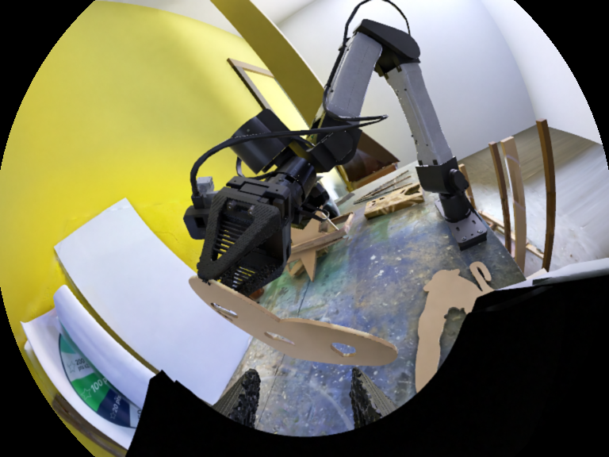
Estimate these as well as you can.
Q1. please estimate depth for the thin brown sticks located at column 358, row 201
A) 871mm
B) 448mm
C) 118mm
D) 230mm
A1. A

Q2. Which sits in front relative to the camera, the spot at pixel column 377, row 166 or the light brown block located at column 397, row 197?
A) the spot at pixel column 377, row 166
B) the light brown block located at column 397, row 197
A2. B

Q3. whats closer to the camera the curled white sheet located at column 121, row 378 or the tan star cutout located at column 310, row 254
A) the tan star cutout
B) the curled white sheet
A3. B

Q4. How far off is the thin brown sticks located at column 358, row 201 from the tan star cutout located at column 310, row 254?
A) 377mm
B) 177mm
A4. A

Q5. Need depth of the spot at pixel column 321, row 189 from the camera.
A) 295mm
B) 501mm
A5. A

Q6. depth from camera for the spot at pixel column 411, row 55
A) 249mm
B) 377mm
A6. A

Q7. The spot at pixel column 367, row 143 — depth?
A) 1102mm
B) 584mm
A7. A

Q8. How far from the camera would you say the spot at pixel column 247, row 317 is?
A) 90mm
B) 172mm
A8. B

